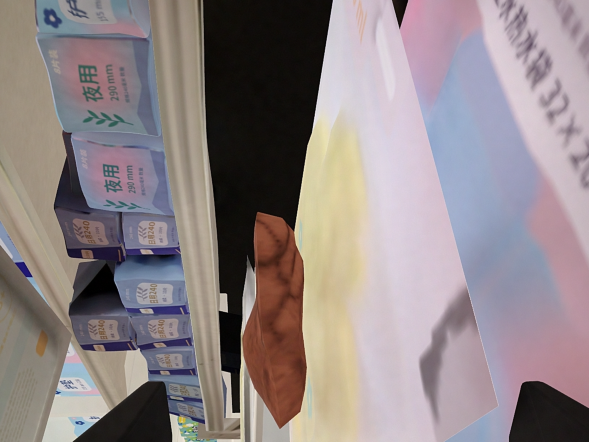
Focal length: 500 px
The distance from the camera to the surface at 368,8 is 16 cm.
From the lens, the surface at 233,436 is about 133 cm away.
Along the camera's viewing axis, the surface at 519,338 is 14 cm out.
